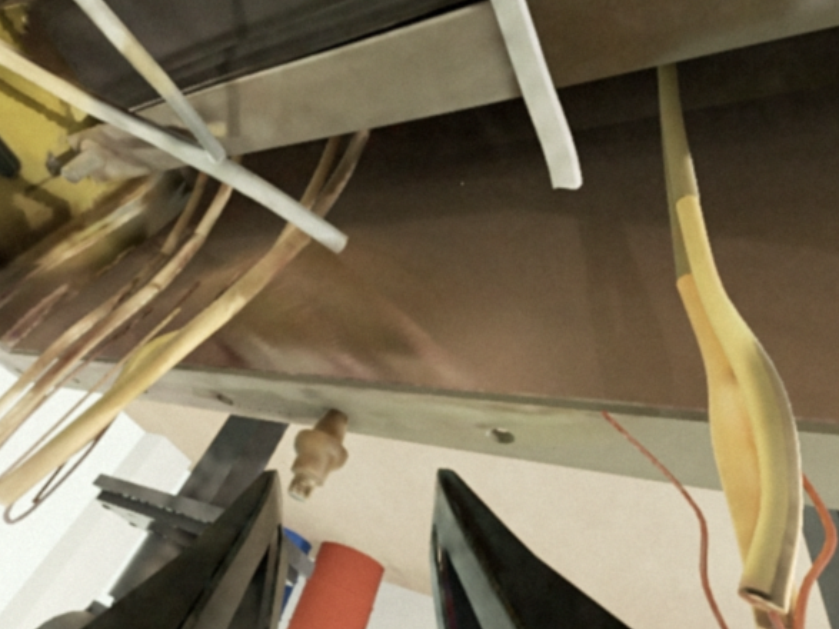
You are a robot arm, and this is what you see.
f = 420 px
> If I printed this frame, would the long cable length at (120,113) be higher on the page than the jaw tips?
yes
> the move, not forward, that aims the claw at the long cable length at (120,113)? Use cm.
left 10.5 centimetres, up 8.3 centimetres
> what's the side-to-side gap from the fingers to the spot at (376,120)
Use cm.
right 1.2 centimetres
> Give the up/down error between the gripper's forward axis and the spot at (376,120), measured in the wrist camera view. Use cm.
up 8.2 centimetres
